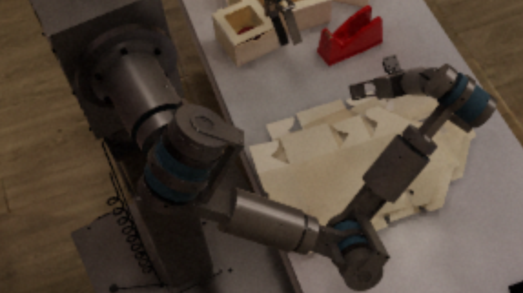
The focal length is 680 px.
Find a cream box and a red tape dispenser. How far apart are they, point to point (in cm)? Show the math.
Cream box: pixel (235, 17), depth ≈ 180.2 cm
Red tape dispenser: pixel (356, 30), depth ≈ 184.1 cm
Gap across the image ≈ 32.5 cm
Depth gap = 184.1 - 180.2 = 3.9 cm
Straight-line distance = sqrt(gap across the image^2 + depth gap^2) = sqrt(32.5^2 + 3.9^2) = 32.7 cm
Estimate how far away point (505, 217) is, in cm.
157.2
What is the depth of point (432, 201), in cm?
157.7
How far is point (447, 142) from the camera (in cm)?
166.7
